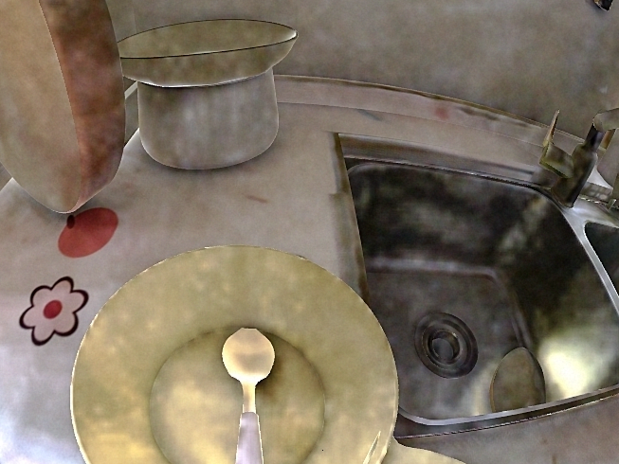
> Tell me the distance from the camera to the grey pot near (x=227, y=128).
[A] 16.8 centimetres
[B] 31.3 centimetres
[B] 31.3 centimetres
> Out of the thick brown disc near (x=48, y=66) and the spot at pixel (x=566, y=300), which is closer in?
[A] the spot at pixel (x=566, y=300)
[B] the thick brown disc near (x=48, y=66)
[B] the thick brown disc near (x=48, y=66)
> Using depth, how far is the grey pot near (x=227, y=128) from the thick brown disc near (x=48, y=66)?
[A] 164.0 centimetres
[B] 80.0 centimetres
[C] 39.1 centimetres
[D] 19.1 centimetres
[D] 19.1 centimetres
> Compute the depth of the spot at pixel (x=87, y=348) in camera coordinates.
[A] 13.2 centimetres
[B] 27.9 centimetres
[A] 13.2 centimetres
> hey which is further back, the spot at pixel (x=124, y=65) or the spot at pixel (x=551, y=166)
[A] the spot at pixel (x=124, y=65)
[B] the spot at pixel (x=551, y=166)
[B] the spot at pixel (x=551, y=166)
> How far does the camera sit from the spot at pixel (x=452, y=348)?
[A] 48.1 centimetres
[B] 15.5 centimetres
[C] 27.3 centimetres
[A] 48.1 centimetres
